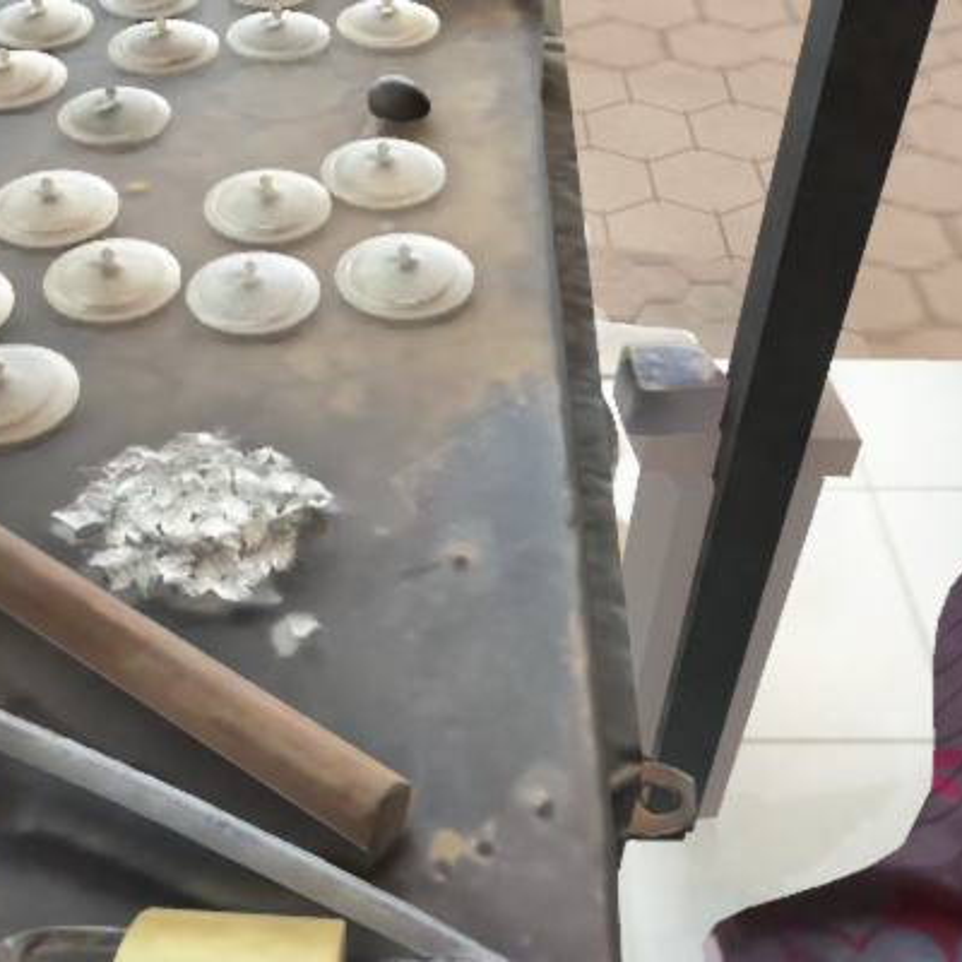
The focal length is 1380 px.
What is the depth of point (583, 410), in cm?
29.0
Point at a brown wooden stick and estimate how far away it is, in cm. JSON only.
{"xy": [27, 588], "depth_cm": 21.4}
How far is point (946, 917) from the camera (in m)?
0.545
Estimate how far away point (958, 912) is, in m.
0.547
